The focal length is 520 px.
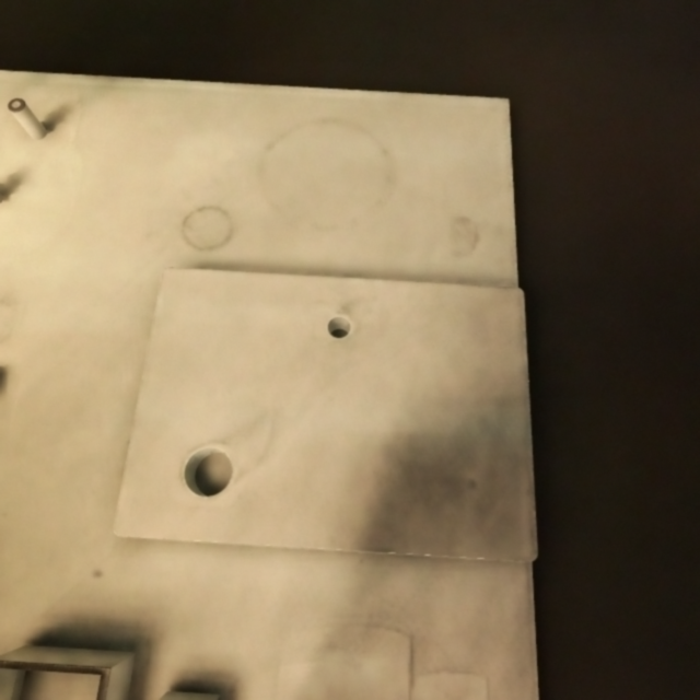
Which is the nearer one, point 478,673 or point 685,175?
point 478,673

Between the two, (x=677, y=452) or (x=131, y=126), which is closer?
(x=677, y=452)

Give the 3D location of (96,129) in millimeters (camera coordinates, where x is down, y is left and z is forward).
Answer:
(-108, 124, 253)

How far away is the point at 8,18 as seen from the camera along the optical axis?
284 mm

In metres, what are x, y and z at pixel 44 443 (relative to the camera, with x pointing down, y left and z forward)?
(0.037, 0.121, 0.204)

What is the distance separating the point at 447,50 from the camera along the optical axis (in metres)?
0.280

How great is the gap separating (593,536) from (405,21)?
27.7 cm

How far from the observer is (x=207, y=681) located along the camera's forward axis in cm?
17.9

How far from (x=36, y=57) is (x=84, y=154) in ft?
0.258

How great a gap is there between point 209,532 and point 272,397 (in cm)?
5.2

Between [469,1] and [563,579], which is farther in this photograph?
[469,1]

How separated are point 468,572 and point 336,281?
123 millimetres

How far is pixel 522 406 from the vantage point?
0.648 feet

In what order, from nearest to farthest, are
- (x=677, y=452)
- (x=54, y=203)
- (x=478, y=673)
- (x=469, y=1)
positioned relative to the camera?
(x=478, y=673)
(x=677, y=452)
(x=54, y=203)
(x=469, y=1)

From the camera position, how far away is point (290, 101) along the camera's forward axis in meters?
0.260

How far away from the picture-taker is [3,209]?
23.8 cm

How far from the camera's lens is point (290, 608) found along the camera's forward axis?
187 mm

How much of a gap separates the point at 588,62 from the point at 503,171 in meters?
0.094

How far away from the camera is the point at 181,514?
0.602 ft

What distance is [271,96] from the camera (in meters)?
0.260

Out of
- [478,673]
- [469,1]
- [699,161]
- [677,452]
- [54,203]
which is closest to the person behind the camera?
[478,673]

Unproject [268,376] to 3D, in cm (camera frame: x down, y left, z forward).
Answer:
(1.0, 3.2, 20.0)

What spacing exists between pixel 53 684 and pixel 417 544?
0.135 meters
